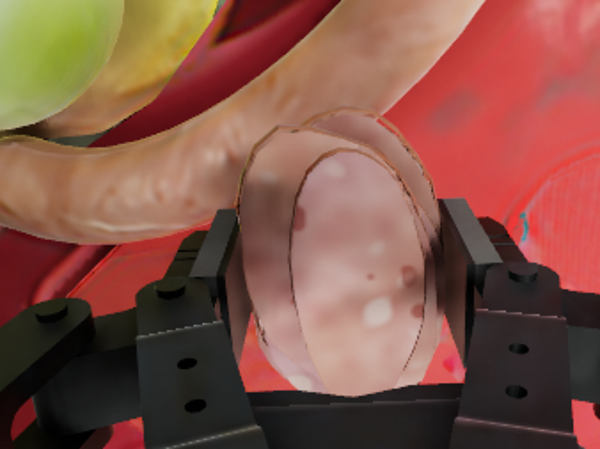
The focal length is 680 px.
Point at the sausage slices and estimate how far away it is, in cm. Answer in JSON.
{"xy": [345, 235], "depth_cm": 13.4}
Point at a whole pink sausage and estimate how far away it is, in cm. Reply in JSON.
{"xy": [100, 204], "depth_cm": 20.2}
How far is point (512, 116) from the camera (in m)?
0.22
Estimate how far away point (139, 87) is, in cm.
22.4
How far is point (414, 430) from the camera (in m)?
0.08
